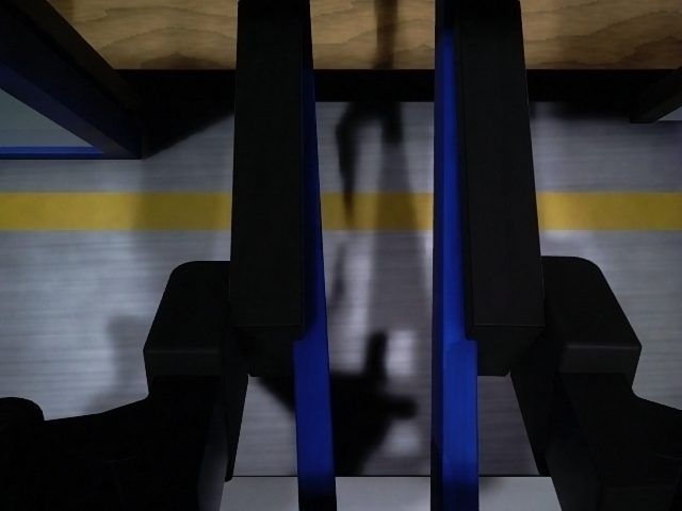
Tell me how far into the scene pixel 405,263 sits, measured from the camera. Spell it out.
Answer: one hundred sixty-eight millimetres
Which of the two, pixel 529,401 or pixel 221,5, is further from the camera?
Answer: pixel 221,5
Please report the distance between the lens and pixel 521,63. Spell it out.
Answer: ninety-seven millimetres
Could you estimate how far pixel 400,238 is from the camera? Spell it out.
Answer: one hundred sixty-eight millimetres
